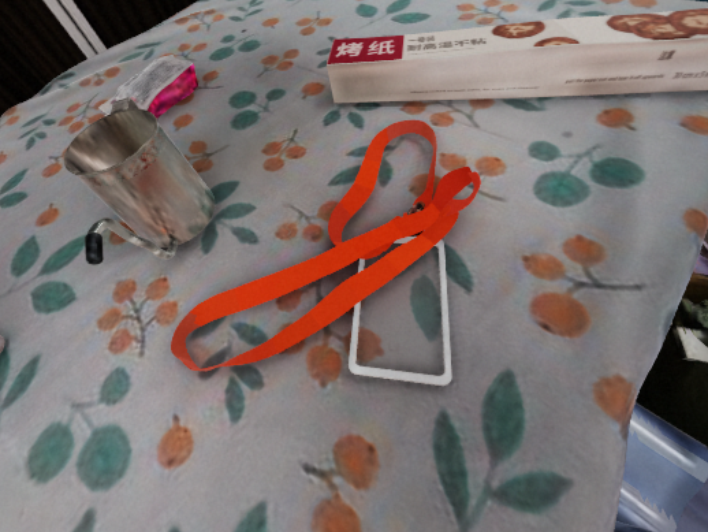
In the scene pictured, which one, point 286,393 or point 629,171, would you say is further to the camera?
point 629,171

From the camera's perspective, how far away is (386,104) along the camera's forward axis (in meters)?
0.320

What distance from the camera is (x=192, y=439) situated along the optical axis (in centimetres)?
18.9

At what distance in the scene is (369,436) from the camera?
0.598 feet

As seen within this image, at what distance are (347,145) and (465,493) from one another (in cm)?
26.1

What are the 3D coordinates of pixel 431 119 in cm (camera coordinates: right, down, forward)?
(6.9, -13.5, 30.2)

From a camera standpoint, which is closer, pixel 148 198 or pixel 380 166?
pixel 148 198

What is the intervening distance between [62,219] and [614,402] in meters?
0.442

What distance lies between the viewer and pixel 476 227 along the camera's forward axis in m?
0.240

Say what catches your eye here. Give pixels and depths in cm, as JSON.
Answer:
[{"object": "orange lanyard", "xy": [433, 231], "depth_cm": 22.7}, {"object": "silver metal pitcher", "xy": [135, 167], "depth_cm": 19.6}, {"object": "white badge case", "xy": [406, 338], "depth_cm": 20.1}]

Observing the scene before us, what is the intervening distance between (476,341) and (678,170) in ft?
0.634

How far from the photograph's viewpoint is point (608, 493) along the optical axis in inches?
6.56

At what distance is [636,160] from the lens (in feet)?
0.824

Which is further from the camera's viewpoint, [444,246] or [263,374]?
[444,246]

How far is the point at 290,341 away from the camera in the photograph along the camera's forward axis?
0.674ft

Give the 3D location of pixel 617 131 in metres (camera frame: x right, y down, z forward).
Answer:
(0.203, -0.105, 0.268)

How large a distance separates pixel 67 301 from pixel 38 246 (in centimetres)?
8.4

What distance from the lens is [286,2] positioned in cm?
47.3
